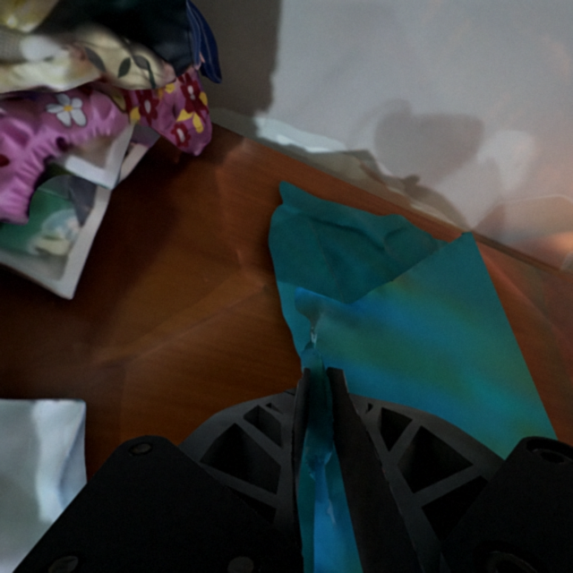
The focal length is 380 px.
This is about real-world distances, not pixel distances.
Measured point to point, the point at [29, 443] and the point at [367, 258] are 8.2 inches apart.
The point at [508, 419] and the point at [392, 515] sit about 4.7 inches from each other.
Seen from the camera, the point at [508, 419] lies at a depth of 5.7 inches.
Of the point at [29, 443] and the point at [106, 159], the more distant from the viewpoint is the point at [106, 159].
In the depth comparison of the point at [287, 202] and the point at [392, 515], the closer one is the point at [392, 515].
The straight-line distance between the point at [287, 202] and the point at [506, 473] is 9.4 inches.
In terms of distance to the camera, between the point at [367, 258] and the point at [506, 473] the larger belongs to the point at [367, 258].
